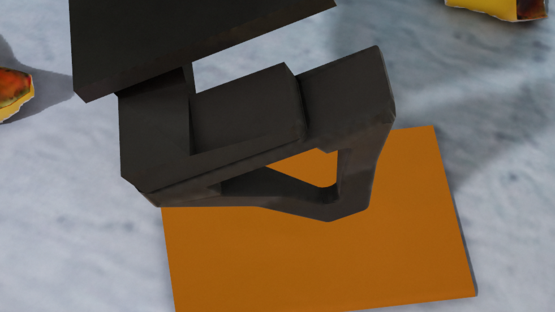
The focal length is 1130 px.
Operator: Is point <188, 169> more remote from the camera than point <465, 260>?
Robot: no
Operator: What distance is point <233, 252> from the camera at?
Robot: 39.6cm
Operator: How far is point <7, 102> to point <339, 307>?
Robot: 14.7cm
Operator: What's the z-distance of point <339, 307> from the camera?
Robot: 38.2cm
